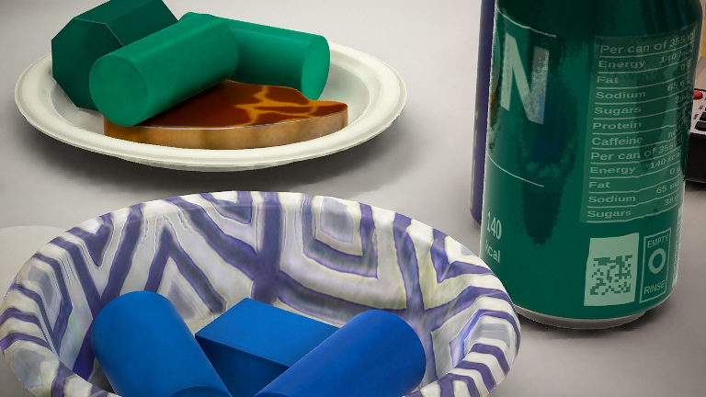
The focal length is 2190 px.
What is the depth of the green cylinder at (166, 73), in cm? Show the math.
Real span ≈ 2.8 cm
Opposite edges: (147, 35), (180, 101)
Span in the image = √((180 − 147)² + (101 − 35)²) = 74 px
Depth = focal length × real span / span in the image = 2190 × 2.8 / 74 = 82.9 cm
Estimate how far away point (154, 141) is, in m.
0.827
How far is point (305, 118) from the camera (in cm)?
83.5
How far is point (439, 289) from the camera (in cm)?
66.8
